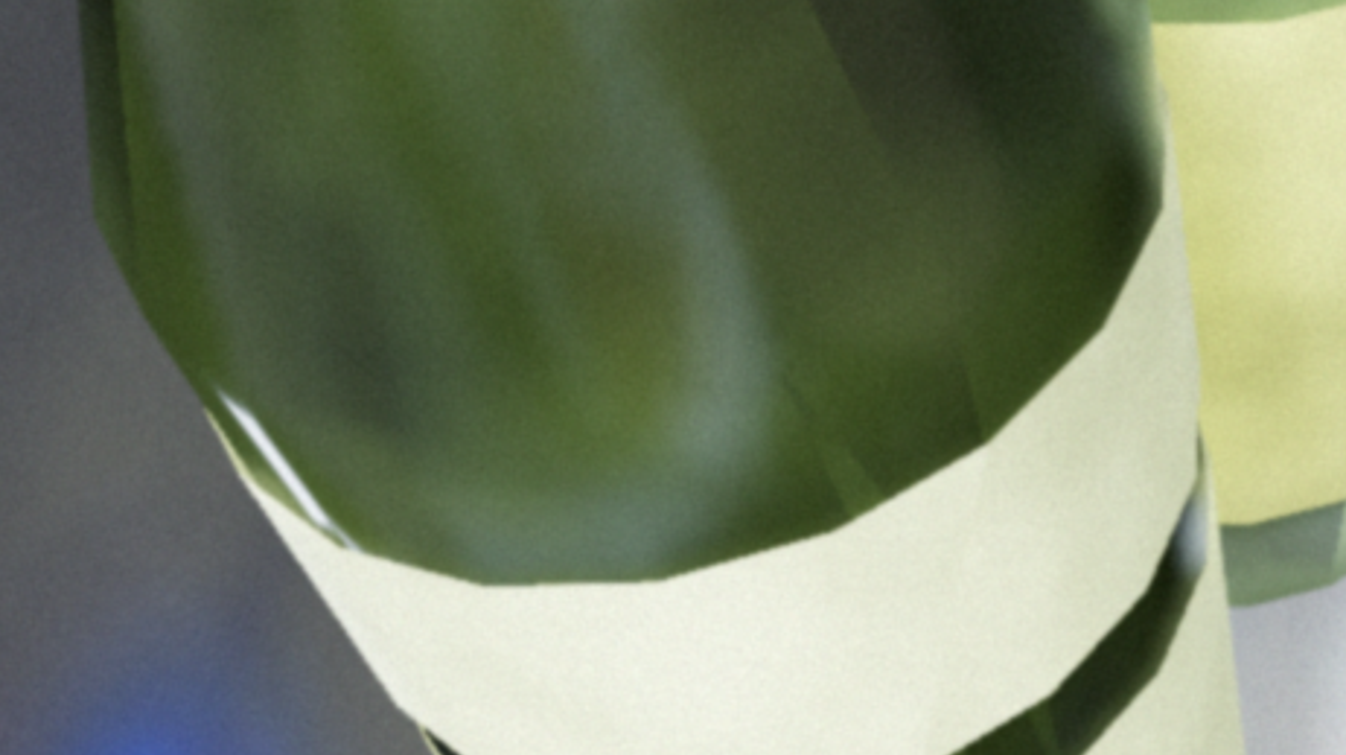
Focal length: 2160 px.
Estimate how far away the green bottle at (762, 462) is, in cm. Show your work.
True span ~ 6.6 cm
Edge pixels: (271, 520), (1196, 412)
Span in the image = sqrt((1196 - 271)**2 + (520 - 412)**2) = 931 px
Depth = focal length * true span / span in the image = 2160 * 6.6 / 931 = 15.3 cm
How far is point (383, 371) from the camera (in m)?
0.124
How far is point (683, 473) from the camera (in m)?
0.129
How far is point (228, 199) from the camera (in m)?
0.123
